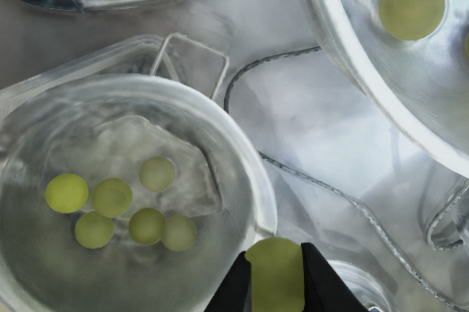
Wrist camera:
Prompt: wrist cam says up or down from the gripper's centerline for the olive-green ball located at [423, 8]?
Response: Up.

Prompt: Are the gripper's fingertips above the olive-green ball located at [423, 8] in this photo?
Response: No.

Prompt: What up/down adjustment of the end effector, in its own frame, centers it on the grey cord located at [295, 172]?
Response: Down by 8.8 cm.

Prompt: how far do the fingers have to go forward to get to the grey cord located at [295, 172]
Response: 19.1 cm.

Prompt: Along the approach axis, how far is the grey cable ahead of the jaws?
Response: 19.3 cm.

